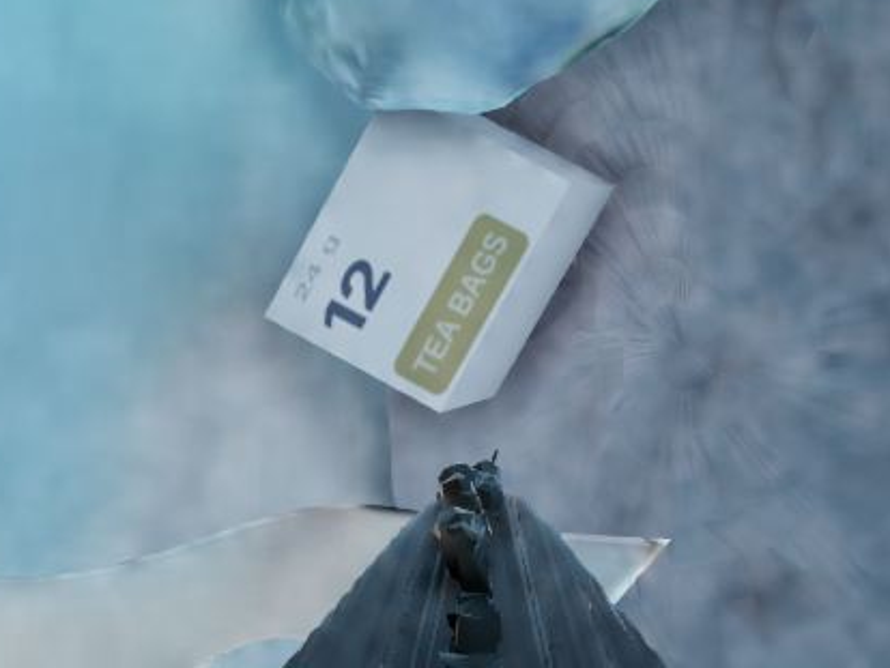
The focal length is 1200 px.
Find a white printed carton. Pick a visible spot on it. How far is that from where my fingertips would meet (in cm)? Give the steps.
Where the fingertips would meet: at (477, 572), depth ≈ 7.8 cm
White printed carton: at (501, 215), depth ≈ 23.6 cm
Ahead = object depth - fingertip depth = 23.6 - 7.8 = 15.8 cm
Right of the fingertips ≈ 0.4 cm
Down from the fingertips ≈ -2.6 cm
Distance = √(ahead² + right² + down²) = √(15.8² + 0.4² + (-2.6)²) = 16.0 cm
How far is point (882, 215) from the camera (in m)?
0.230
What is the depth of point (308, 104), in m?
0.294
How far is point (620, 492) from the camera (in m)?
0.256
